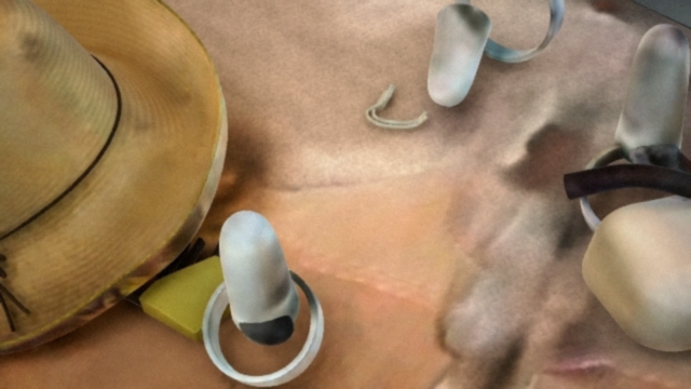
> Tell me how far into the scene the white vr headset at pixel (635, 269) sits, measured from the camera. Use cm.
51.6
> Range to the white vr controller at pixel (245, 264), in cm?
49.5
> Estimate the camera's range to the spot at pixel (107, 209). Use cm.
59.6
> Depth to the spot at pixel (435, 106), please. Use cm.
71.7
> Report the depth value at the spot at pixel (677, 238). Use cm.
50.7
> How far back from the lens is the spot at pixel (125, 74), in cm?
67.6
> Depth of the spot at pixel (690, 192) from the viewer, in cm?
52.0
> Looking at this photo, what's the depth of the spot at pixel (192, 371), in cm?
57.6
